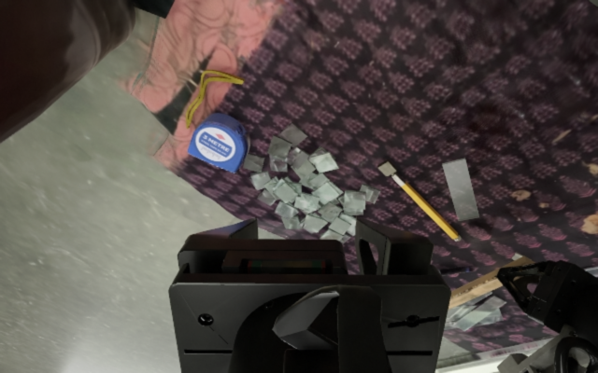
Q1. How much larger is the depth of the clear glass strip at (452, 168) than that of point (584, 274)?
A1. Around 9.9 cm deeper.

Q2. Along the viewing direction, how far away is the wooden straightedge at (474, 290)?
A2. Looks like 45.3 cm.

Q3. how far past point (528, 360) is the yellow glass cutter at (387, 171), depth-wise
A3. Roughly 9.5 cm.

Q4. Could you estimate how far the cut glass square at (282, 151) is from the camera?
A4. I'd estimate 45.0 cm.

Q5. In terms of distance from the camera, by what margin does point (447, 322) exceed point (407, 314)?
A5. About 51.2 cm.

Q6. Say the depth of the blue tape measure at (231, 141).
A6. Approximately 42.3 cm.

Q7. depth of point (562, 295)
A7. Somewhere near 31.8 cm.

